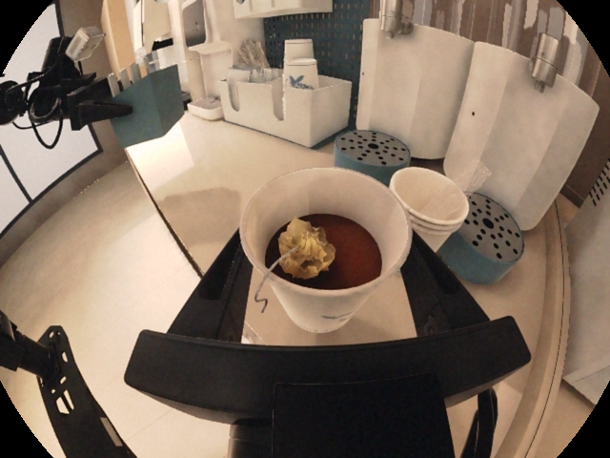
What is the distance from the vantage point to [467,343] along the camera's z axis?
43 millimetres

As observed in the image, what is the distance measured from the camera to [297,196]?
5.21 inches

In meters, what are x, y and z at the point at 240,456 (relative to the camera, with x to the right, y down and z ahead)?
(-0.013, 0.046, 0.030)

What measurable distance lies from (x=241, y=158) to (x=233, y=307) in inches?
14.14

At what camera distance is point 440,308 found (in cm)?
6.6

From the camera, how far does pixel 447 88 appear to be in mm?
258

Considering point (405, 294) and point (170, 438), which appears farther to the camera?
point (170, 438)

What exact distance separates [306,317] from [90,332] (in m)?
1.689

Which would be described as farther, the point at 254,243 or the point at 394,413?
the point at 254,243

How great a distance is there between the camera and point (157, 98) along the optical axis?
19.8 cm

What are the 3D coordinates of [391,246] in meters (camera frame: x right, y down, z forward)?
(0.043, 0.009, 0.111)

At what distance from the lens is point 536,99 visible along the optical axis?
0.461 ft

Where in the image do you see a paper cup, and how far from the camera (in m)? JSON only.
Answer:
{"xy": [358, 219], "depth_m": 0.137}

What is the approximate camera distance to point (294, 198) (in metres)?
0.133

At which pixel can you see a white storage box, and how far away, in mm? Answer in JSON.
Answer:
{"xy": [312, 128], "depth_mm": 376}

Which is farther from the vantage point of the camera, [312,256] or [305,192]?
[305,192]

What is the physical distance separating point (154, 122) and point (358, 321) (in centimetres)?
30.6

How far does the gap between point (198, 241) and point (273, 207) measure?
18.3 centimetres

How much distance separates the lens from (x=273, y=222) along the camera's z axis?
0.425 feet
